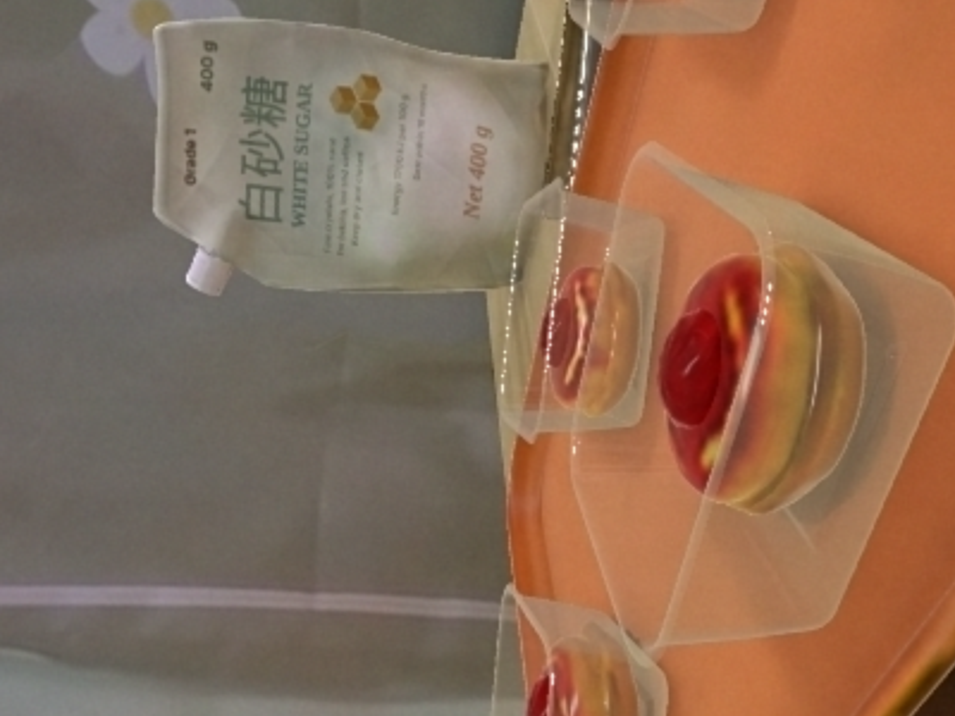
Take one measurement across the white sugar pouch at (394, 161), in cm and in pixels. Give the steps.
Real size ≈ 19.5 cm
Endpoints: (155, 145), (544, 171)
Size in pixels = √((544 - 155)² + (171 - 145)²) = 390 px
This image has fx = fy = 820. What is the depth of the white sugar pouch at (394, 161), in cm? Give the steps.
Distance from the camera = focal length × real size / size in pixels = 820 × 19.5 / 390 = 41.0 cm
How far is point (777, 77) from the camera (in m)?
0.16
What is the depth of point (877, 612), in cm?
11.5
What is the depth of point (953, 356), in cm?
10.4
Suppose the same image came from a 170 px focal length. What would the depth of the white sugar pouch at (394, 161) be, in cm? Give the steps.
Distance from the camera = focal length × real size / size in pixels = 170 × 19.5 / 390 = 8.5 cm
